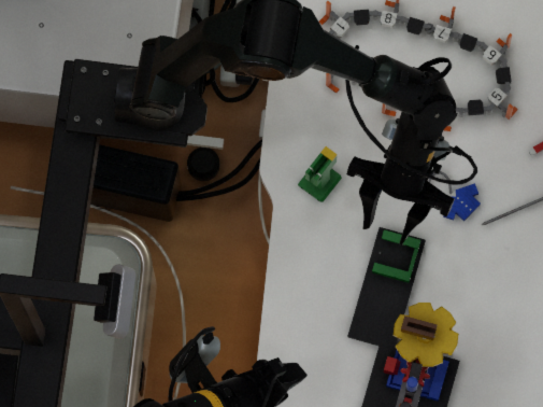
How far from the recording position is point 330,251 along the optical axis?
146.66 inches

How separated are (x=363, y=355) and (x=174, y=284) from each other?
842 mm

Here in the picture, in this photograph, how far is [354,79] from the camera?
10.813 feet

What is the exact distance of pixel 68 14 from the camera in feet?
13.69

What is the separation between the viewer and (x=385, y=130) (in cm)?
351.7

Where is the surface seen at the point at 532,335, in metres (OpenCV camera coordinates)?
(0.365, 0.184, 3.689)

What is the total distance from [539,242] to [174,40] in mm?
631

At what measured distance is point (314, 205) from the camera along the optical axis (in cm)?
374.3

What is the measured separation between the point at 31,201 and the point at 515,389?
115.7cm

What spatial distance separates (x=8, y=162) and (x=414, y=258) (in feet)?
3.49

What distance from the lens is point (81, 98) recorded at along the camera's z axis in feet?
11.81

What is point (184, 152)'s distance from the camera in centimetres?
453.1

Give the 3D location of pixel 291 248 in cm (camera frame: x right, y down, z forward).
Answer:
(2.9, 6.3, 372.7)

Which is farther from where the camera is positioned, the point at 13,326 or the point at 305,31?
the point at 13,326

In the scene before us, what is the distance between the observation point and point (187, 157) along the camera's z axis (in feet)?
14.86

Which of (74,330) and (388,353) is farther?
(74,330)
